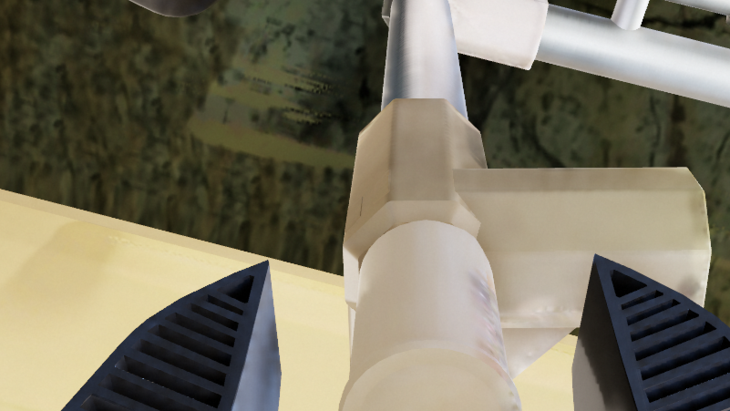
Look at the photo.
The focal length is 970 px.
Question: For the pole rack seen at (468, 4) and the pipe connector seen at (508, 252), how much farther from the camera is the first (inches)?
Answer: 7.7

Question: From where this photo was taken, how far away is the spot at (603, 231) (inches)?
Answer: 5.9

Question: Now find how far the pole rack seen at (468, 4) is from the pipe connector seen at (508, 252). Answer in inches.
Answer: 8.3

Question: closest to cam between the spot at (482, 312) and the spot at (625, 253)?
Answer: spot at (482, 312)

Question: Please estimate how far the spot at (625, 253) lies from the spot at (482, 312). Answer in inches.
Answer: 1.3

